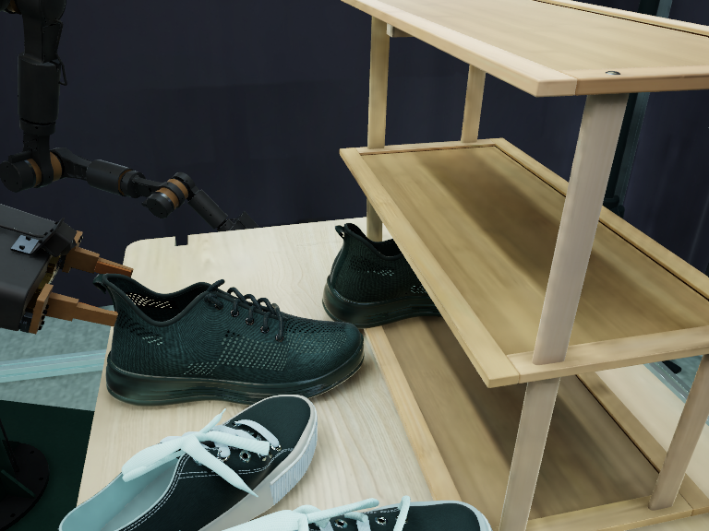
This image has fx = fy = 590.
Give me the range from the camera to the black mesh sneaker at [213, 353]. (in m) Leave out the unit. 0.58
Let me know the depth of the spot at pixel [402, 178]. (in m) Leave out the unit. 0.66
distance from the black mesh sneaker at [213, 353] to the spot at pixel [246, 29] in m? Leave out the unit. 1.52
what depth is the spot at pixel [77, 322] at
(in m) Leave out the unit. 2.11
Camera-to-spot at pixel [335, 298] range in m? Leave out the unit. 0.70
does the spot at pixel [338, 185] sit closer to the lens than the spot at pixel [246, 29] does
(Y/N) N
Camera distance of the spot at pixel [315, 28] in m? Leave out the unit. 1.89
